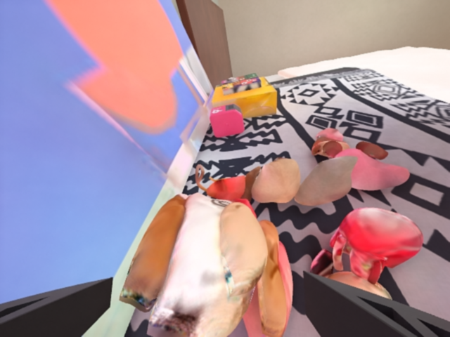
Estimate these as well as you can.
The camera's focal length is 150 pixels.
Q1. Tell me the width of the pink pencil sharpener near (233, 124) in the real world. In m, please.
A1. I'd put it at 0.076 m.

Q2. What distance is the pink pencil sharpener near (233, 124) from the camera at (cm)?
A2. 35.5 cm or so.

